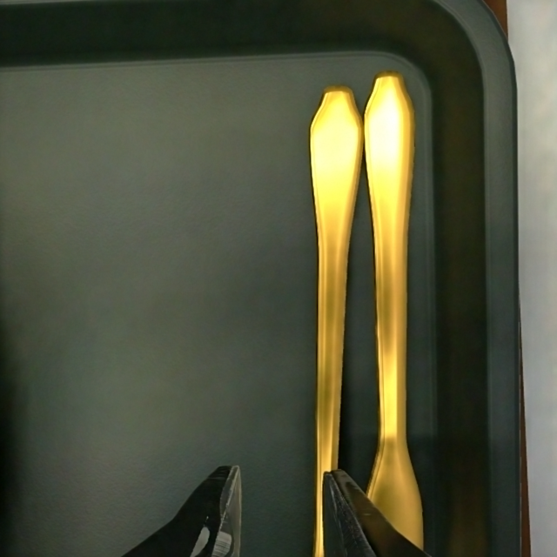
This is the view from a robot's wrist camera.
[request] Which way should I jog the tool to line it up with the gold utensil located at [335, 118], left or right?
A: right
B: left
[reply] A
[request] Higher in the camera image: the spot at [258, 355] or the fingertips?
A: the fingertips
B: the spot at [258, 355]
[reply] B
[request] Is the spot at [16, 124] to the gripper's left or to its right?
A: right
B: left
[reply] B
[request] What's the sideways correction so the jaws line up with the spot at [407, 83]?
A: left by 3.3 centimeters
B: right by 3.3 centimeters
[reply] B
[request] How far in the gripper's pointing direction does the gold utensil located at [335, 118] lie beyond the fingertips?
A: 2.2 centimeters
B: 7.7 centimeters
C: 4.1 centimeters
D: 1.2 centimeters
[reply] B
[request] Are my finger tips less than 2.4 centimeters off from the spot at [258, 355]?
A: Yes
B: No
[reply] B
